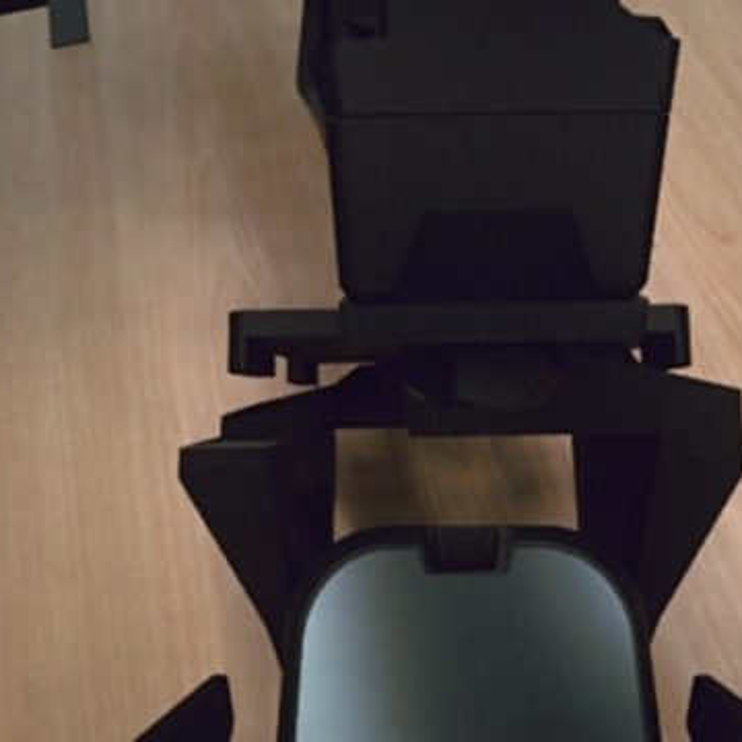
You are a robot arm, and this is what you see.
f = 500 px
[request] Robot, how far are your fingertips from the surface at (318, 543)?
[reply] 2.4 inches
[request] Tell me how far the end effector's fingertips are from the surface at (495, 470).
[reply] 3.8 inches
